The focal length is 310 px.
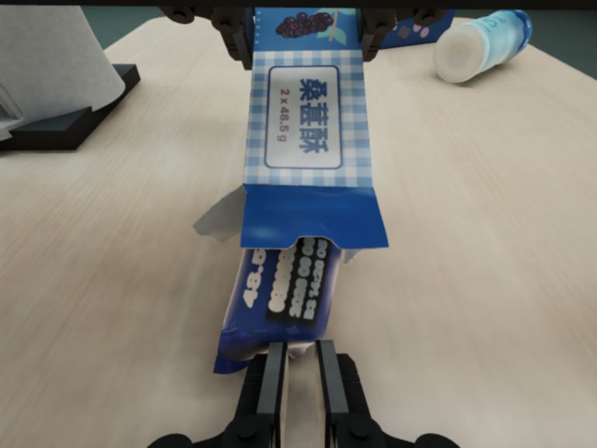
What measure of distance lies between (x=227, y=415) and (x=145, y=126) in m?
0.281

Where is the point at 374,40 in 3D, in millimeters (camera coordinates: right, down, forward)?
(38, -92, 157)

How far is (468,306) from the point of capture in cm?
16.7

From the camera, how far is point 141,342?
5.96 inches

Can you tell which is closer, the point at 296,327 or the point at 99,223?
the point at 296,327

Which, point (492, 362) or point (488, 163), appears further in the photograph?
point (488, 163)

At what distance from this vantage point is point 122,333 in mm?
155

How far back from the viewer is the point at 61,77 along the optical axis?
0.274m

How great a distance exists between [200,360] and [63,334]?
0.072 metres

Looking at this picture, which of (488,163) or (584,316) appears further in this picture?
(488,163)

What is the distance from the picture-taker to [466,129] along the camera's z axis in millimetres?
310

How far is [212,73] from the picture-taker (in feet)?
1.377

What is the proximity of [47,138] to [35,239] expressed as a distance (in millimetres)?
115

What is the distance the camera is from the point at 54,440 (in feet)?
0.403

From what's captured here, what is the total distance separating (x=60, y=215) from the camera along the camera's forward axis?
217mm

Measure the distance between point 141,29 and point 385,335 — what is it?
2.258ft

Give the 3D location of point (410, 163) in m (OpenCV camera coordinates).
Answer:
(0.095, -0.051, 0.265)

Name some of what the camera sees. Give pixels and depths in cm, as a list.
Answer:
- long open blue box (303, 148): 13.3 cm
- light blue bottle (469, 57): 37.0 cm
